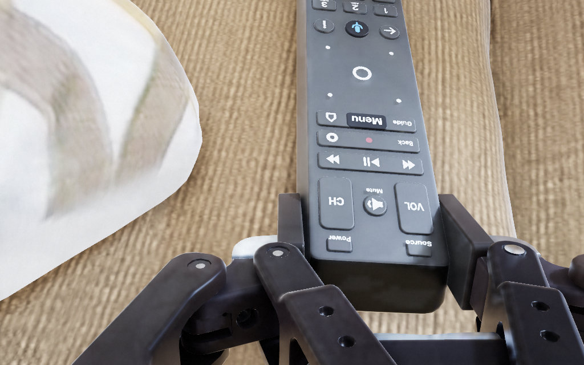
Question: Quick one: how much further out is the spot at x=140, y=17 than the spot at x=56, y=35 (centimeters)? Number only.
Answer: 4.1

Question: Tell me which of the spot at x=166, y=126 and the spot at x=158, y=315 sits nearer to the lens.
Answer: spot at x=158, y=315

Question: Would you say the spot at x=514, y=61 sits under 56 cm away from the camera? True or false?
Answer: true

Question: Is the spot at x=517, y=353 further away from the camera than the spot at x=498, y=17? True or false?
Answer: false

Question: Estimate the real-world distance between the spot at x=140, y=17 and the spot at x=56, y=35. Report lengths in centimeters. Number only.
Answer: 4.6

